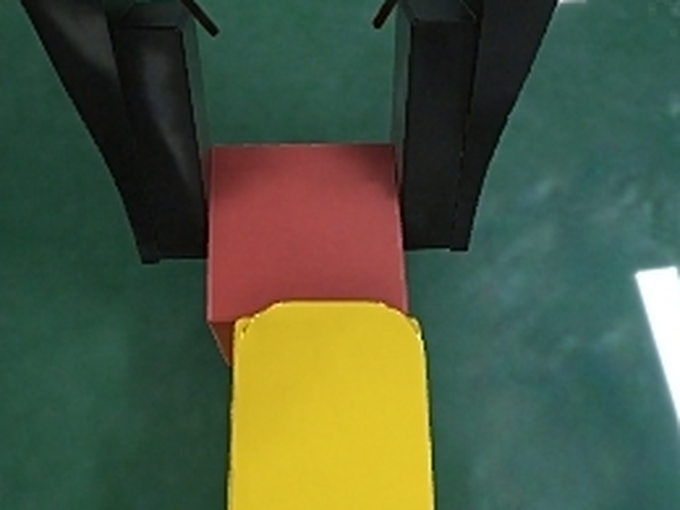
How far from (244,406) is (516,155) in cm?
11.1

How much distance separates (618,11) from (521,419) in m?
0.118

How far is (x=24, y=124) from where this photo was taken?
170 millimetres

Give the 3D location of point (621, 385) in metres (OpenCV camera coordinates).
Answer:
(0.063, 0.030, 0.150)

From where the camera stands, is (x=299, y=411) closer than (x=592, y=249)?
Yes

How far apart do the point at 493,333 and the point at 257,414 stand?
80mm

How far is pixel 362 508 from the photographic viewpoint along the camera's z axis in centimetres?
8.5

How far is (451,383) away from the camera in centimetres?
14.9

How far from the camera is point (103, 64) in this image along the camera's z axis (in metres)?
0.103

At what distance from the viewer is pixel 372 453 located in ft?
0.288

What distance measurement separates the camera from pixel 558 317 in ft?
0.511

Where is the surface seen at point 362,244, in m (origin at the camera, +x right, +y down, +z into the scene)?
(0.004, -0.002, 0.120)

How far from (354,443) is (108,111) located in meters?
0.065

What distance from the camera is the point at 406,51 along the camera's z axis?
0.366ft

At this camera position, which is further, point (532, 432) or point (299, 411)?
point (532, 432)

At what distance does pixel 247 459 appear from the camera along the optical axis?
0.087 m

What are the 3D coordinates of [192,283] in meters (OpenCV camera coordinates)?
(-0.035, 0.007, 0.155)

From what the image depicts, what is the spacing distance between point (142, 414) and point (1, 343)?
0.037m

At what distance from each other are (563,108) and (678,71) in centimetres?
3.4

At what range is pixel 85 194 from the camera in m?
0.163

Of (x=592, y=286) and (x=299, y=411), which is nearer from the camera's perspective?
(x=299, y=411)
